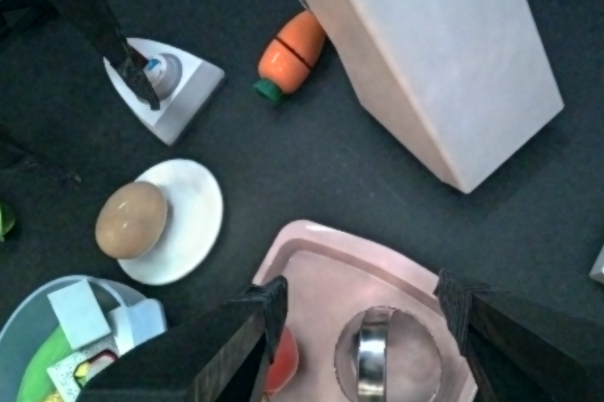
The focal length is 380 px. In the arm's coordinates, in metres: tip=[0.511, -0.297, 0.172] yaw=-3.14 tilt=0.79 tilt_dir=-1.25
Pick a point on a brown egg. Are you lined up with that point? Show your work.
Brown egg: pixel (135, 207)
Going straight down, the gripper lands at: (399, 296)
Gap right in the image ≈ -0.176 m
Gap up in the image ≈ 0.065 m
Image right, in the arm's axes = (cos(yaw), sin(yaw)) = (cos(-3.14), sin(-3.14)) = (-1.000, -0.002)
Image up, in the arm's axes = (-sin(yaw), cos(yaw)) = (0.002, -1.000)
Move = gap right · image right + gap up · image up = -0.176 · (-1.000, -0.002) + 0.065 · (0.002, -1.000) = (0.176, -0.065) m
New position = tip + move = (0.511, -0.297) + (0.176, -0.065) = (0.687, -0.362) m
Distance to move = √(0.176² + (-0.065)²) = 0.188 m
Lined up (within 0.02 m)? 0.188 ≥ 0.02, so no
